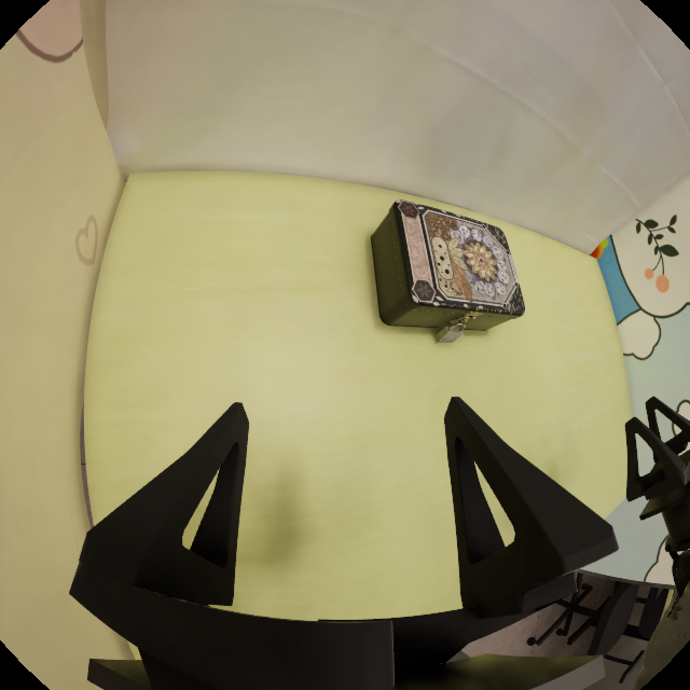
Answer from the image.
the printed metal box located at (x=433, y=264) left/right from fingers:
right by 9 cm
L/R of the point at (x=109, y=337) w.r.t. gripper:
left
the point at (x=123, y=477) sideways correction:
left by 20 cm
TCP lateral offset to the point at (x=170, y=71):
left by 17 cm
